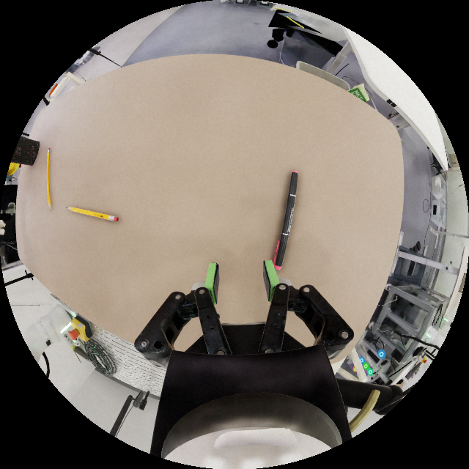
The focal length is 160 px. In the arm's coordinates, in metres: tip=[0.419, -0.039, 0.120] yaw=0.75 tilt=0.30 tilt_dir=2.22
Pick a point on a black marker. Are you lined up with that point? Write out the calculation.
Black marker: at (291, 204)
Where the gripper would land: (239, 256)
Error right in the picture ≈ 0.069 m
Error up in the picture ≈ 0.065 m
Picture right, in the arm's axes = (cos(yaw), sin(yaw)) = (cos(0.75), sin(0.75)) = (0.732, 0.682)
Picture up, in the arm's axes = (-sin(yaw), cos(yaw)) = (-0.682, 0.732)
Move = error right × picture right + error up × picture up = 0.069 × (0.732, 0.682) + 0.065 × (-0.682, 0.732) = (0.006, 0.095) m
Goal = tip + move = (0.419, -0.039) + (0.006, 0.095) = (0.425, 0.056) m
Distance to move = √(0.006² + 0.095²) = 0.095 m
Lined up (within 0.02 m)? 0.095 ≥ 0.02, so no
